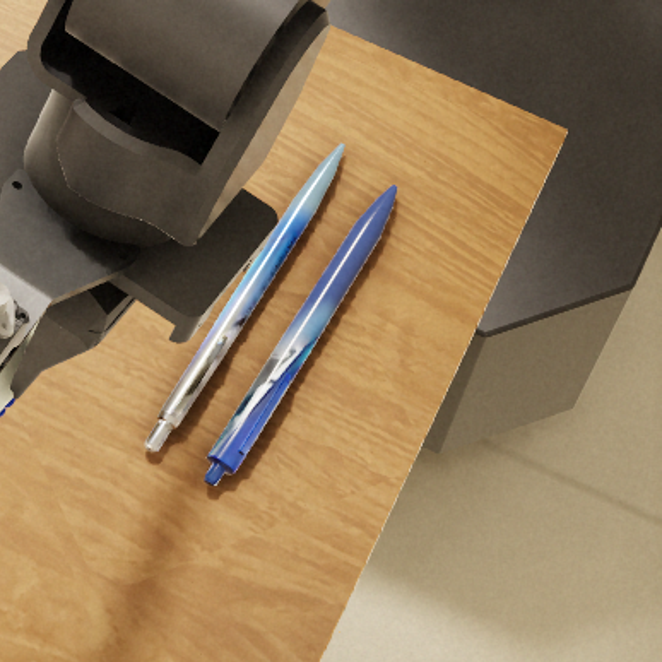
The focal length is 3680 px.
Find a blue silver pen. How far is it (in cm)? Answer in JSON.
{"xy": [254, 276], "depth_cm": 139.8}
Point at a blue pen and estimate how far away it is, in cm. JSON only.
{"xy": [293, 344], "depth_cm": 138.8}
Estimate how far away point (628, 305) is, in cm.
227.4
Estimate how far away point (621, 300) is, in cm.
202.2
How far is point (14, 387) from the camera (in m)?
1.23
